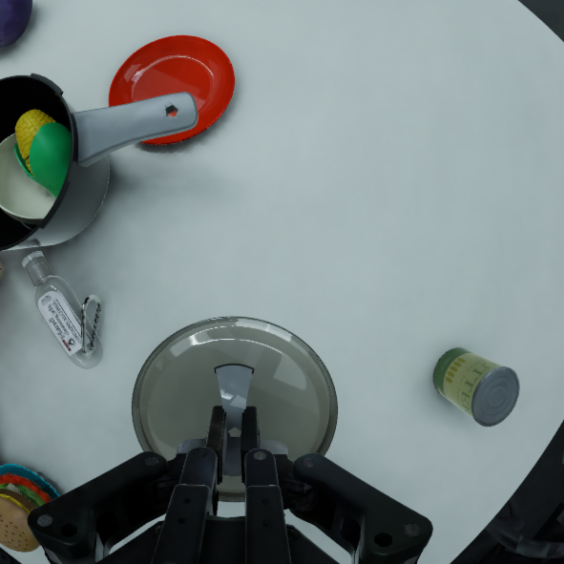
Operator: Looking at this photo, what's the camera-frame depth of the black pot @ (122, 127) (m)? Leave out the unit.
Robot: 0.167
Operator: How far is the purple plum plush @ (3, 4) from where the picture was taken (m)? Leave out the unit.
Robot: 0.170
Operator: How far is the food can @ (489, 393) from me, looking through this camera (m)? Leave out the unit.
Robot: 0.199
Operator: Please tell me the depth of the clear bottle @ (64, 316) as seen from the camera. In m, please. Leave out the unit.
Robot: 0.221
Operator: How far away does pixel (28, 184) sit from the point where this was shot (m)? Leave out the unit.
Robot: 0.209
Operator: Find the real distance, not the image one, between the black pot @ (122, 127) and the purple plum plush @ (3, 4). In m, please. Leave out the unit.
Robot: 0.232
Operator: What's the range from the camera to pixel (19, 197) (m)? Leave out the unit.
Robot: 0.202
